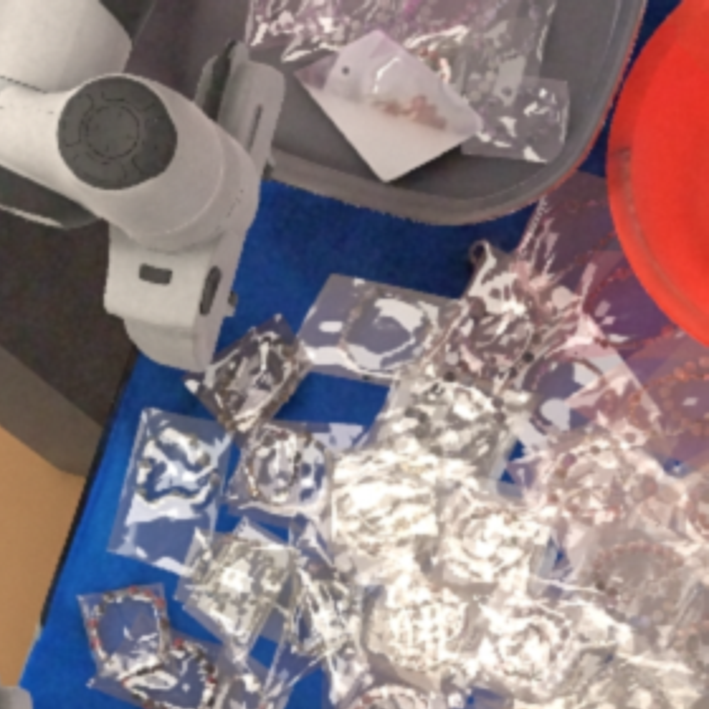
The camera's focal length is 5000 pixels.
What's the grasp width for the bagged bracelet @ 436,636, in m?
about 0.07 m
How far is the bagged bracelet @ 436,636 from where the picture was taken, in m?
about 3.43 m
